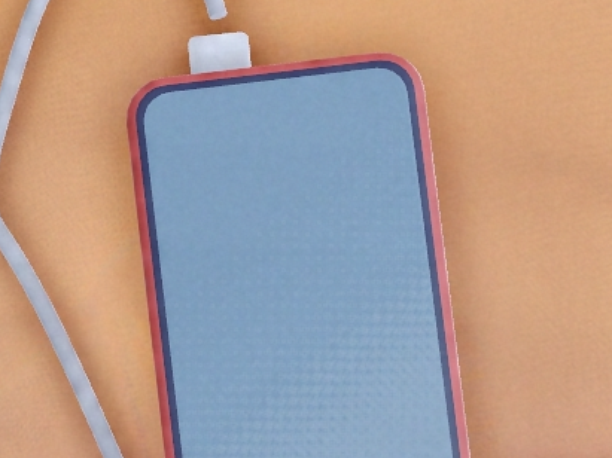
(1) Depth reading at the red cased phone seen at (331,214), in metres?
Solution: ~1.25 m
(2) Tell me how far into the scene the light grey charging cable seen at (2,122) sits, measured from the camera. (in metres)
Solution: ~1.29 m
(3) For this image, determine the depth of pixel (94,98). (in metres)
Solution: ~1.29 m
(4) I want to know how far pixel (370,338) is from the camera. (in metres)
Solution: ~1.24 m
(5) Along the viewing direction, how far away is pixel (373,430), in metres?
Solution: ~1.24 m
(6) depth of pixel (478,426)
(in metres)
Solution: ~1.28 m
